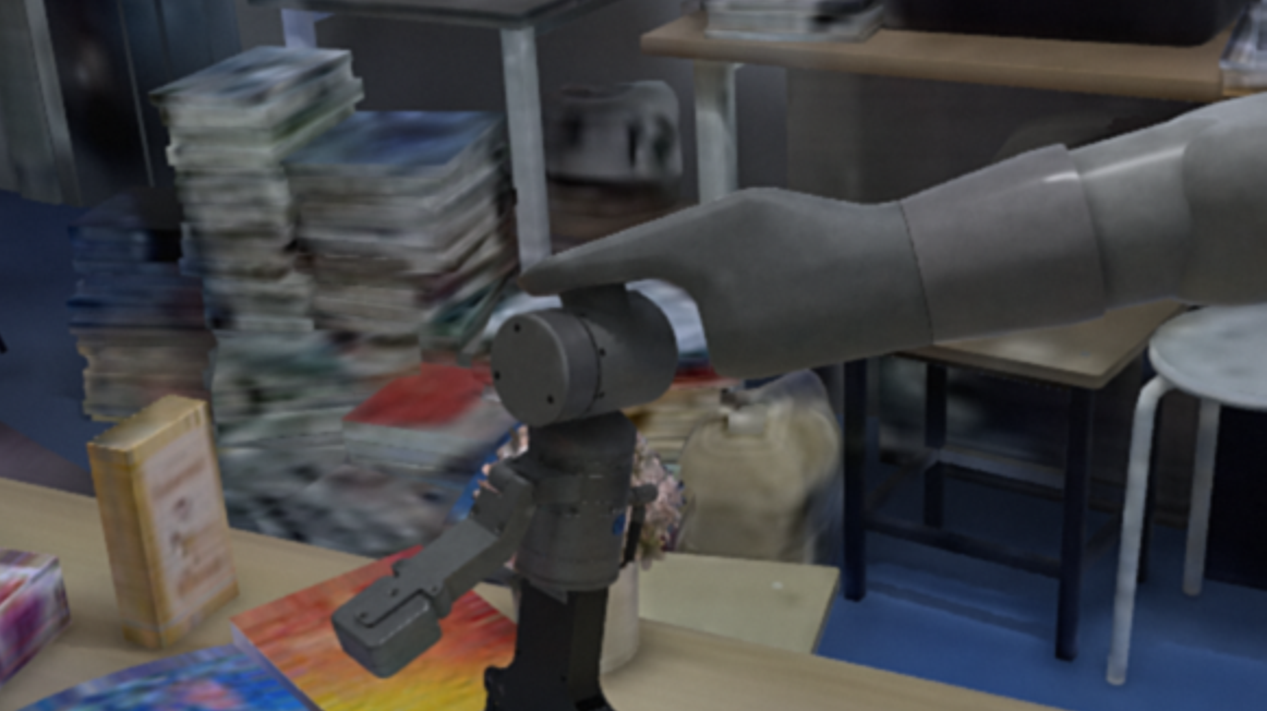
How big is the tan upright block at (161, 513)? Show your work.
Actual size ~ 16.3 cm
Opposite edges: (144, 408), (182, 636)
Size in the image = sqrt((182 - 144)**2 + (636 - 408)**2) = 231 px
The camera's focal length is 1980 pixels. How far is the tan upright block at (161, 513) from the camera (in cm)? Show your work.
Distance from the camera = focal length * actual size / size in the image = 1980 * 16.3 / 231 = 139.7 cm
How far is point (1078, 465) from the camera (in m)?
2.397
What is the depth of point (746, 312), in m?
0.969
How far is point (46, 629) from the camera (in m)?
1.394
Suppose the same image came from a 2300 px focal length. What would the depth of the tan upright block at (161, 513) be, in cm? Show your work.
Distance from the camera = focal length * actual size / size in the image = 2300 * 16.3 / 231 = 162.3 cm
